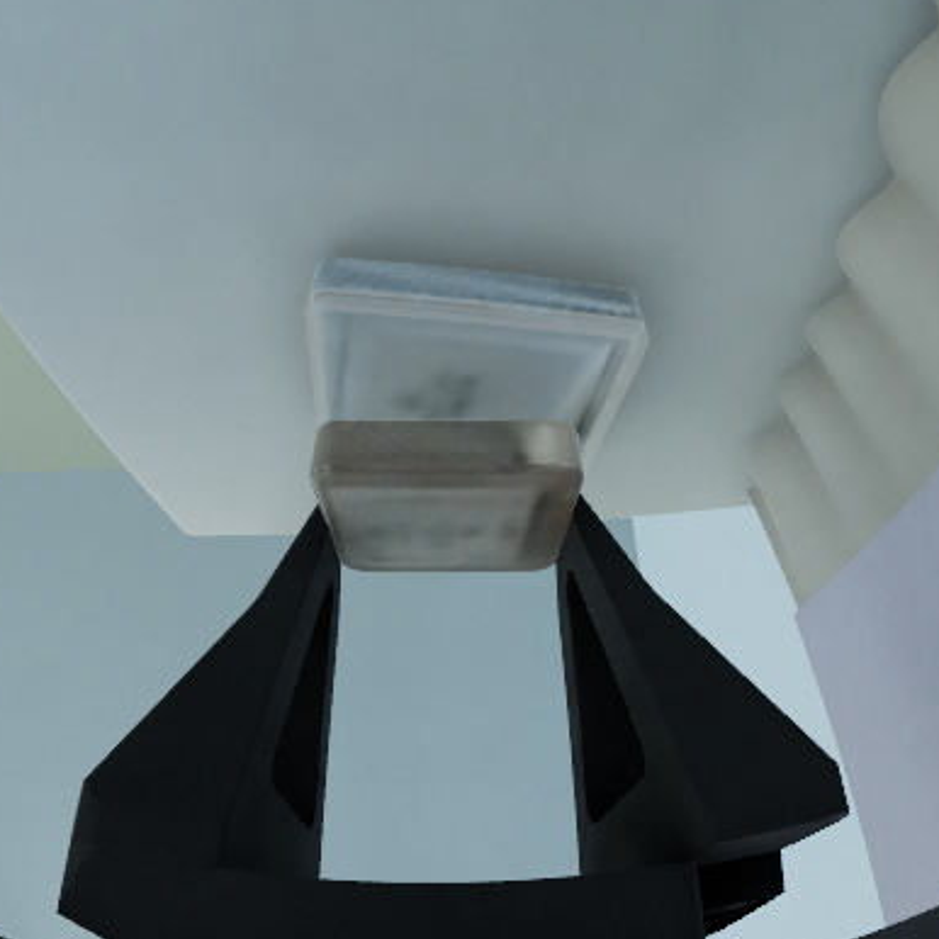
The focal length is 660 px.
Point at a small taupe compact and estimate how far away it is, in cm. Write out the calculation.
Pixel: (380, 514)
Edge pixels: (316, 495), (578, 495)
Span in pixels = 578 - 316 = 262 px
True span: about 4.4 cm
Distance from the camera = focal length * true span / span in pixels = 660 * 4.4 / 262 = 11.1 cm
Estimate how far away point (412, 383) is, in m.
0.160
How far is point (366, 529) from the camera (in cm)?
11.9
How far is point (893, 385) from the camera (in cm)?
12.8
